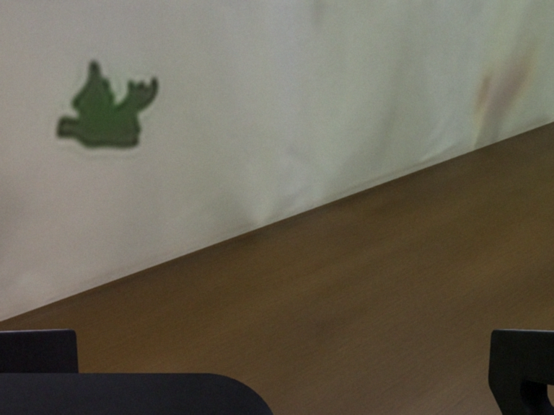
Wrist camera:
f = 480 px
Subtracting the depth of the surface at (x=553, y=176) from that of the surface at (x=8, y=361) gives -31 cm.
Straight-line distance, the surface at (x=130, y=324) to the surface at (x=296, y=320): 9 cm.
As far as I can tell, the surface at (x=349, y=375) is 22 cm from the camera.
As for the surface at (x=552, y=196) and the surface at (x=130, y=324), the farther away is the surface at (x=552, y=196).
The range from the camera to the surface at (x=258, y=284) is 28 cm.
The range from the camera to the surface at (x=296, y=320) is 25 cm.
